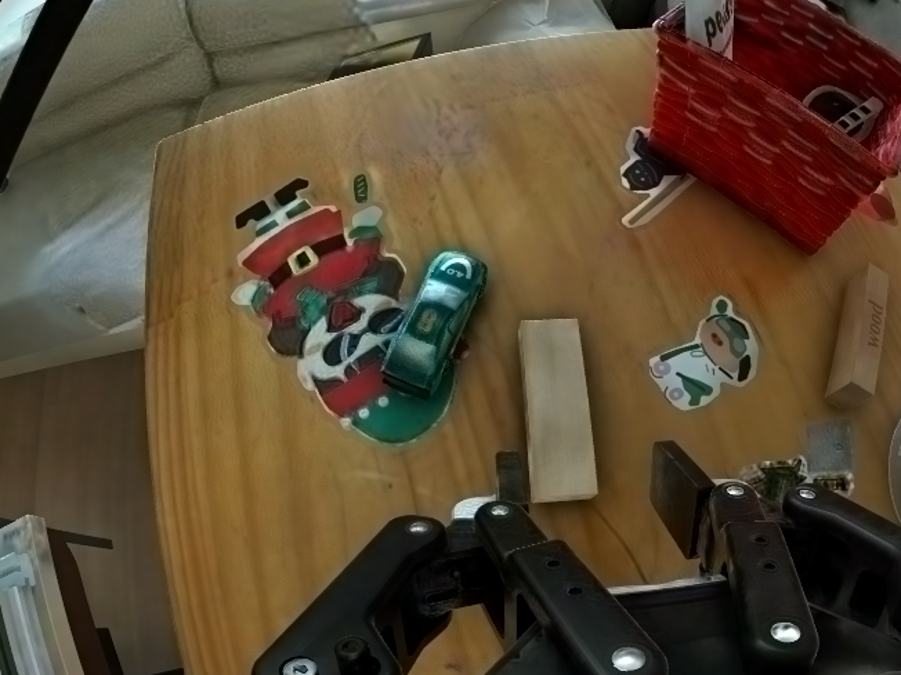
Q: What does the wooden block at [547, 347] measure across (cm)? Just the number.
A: 2.6
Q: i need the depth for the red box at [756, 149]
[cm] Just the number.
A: 22.4
